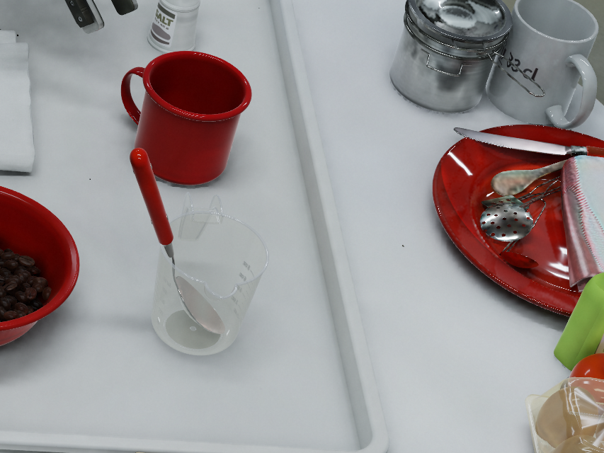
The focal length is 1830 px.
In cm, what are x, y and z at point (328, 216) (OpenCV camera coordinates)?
(2.2, -0.8, 151.0)

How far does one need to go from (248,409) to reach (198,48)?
454 millimetres

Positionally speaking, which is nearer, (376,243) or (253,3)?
(376,243)

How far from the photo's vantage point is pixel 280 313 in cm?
144.5

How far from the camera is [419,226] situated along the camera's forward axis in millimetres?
1576

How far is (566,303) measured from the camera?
151.2cm

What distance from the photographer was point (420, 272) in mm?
1530

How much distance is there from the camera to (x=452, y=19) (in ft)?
5.549

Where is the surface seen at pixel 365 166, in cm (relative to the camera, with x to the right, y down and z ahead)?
(5.6, -5.3, 162.3)

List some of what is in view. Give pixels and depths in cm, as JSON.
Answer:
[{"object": "clear measuring cup", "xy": [214, 262], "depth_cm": 141.0}, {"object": "cylindrical lidded container", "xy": [437, 81], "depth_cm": 168.8}, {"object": "red cup", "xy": [204, 124], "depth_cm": 149.1}]

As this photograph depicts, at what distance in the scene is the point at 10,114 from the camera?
1521 mm

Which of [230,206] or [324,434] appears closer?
[324,434]

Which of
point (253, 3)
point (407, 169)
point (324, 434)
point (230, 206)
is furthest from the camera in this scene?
point (253, 3)

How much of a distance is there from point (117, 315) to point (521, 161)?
44.7 centimetres

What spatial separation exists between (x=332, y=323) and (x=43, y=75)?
365 millimetres

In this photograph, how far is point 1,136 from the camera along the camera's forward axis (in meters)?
1.497

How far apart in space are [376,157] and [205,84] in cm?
17.7

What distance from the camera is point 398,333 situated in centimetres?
146.6
